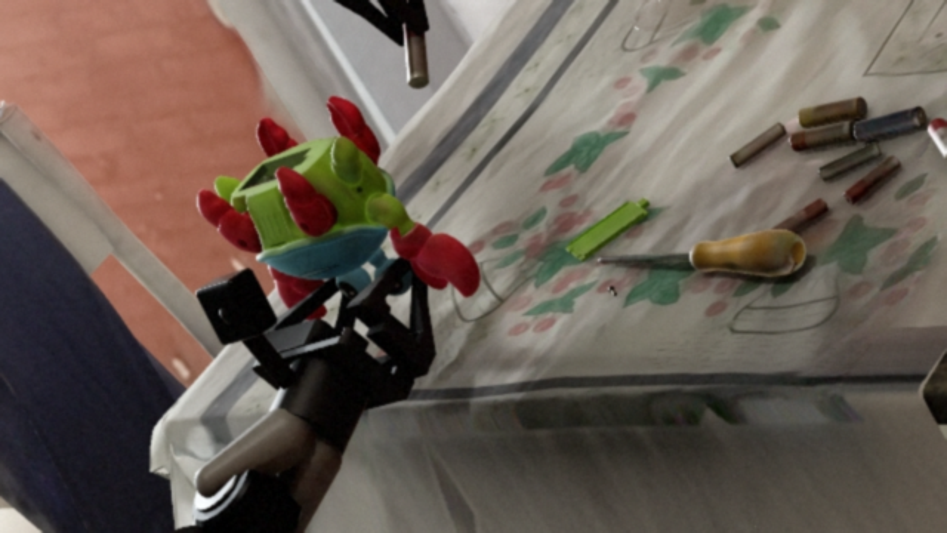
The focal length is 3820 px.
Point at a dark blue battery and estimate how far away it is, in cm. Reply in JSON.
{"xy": [884, 128], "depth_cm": 255.5}
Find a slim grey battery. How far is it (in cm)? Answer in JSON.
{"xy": [752, 150], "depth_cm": 263.1}
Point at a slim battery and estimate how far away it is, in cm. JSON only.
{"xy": [879, 176], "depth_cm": 251.0}
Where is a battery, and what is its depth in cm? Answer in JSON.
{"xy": [810, 120], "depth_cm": 261.9}
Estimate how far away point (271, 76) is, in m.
3.96
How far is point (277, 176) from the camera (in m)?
2.49
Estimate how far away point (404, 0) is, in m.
2.56
